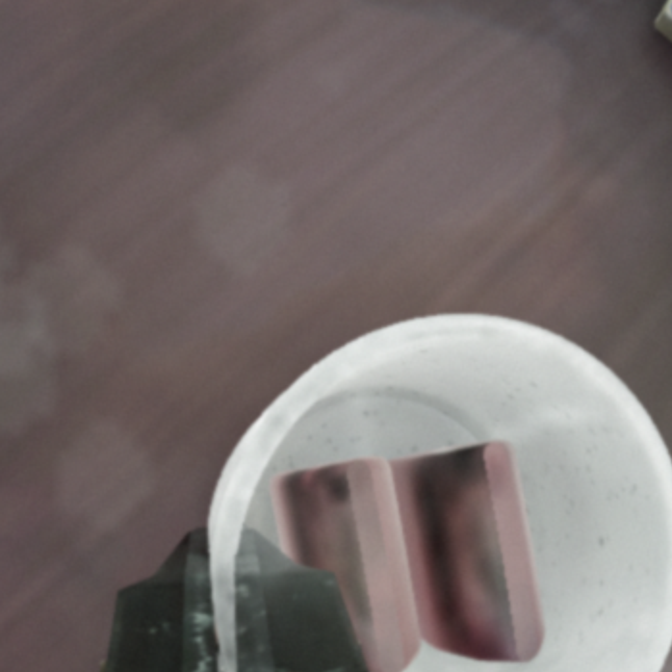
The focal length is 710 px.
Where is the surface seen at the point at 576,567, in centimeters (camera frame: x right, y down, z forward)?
(5.8, 5.3, 15.7)

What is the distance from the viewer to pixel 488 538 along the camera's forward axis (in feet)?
0.47

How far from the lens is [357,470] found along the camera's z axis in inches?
5.48

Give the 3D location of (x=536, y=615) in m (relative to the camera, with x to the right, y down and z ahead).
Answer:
(0.045, 0.058, 0.142)

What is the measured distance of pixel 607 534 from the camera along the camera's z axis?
0.15m

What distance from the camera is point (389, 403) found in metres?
0.19

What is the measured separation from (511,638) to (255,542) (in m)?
0.06

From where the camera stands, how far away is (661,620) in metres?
0.12

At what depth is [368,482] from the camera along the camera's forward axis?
0.14 meters

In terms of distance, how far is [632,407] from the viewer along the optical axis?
0.408 ft

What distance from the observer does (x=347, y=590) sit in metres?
0.14

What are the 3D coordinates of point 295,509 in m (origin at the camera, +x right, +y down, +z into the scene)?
(-0.008, 0.038, 0.152)

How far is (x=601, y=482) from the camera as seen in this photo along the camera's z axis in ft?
0.48
